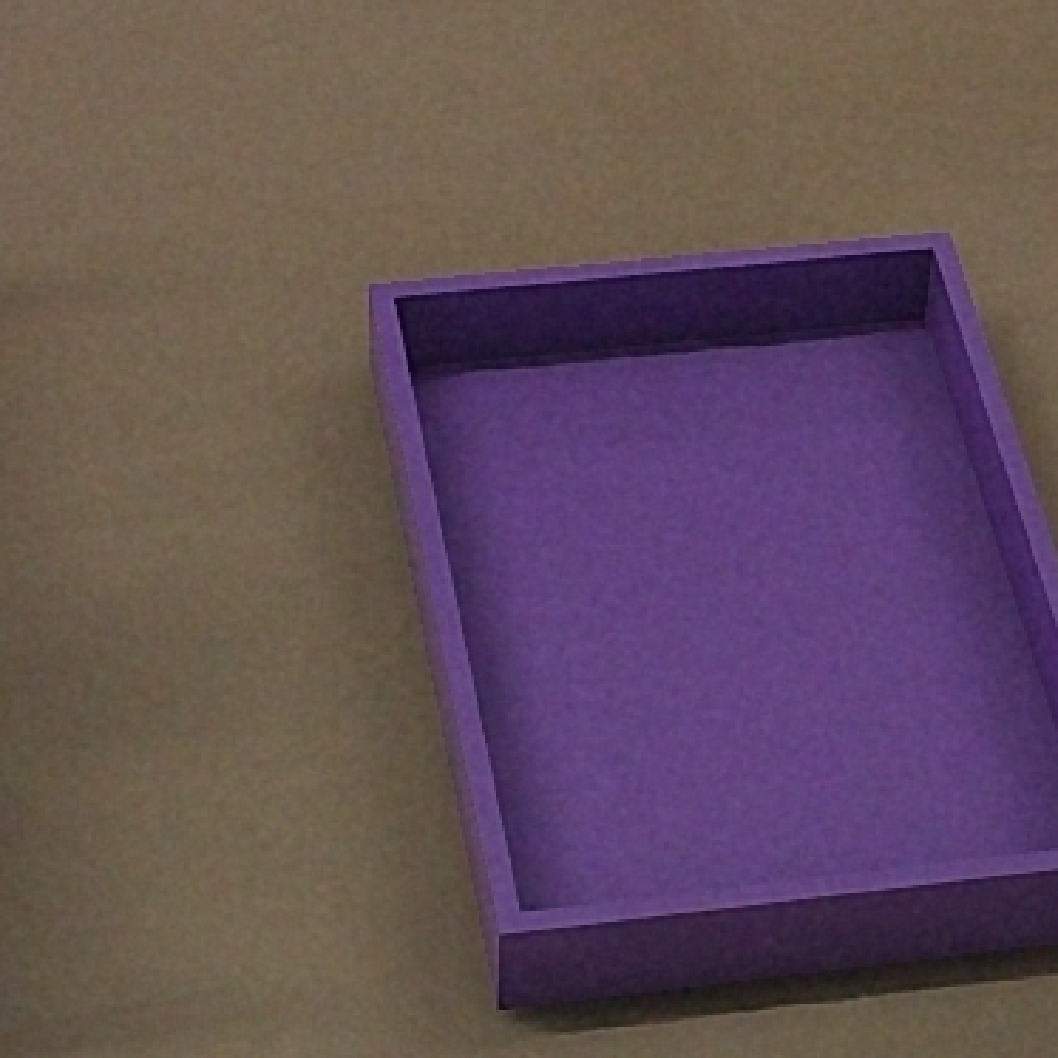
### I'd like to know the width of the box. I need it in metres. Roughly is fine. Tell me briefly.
The real-world width of the box is close to 0.2 metres.

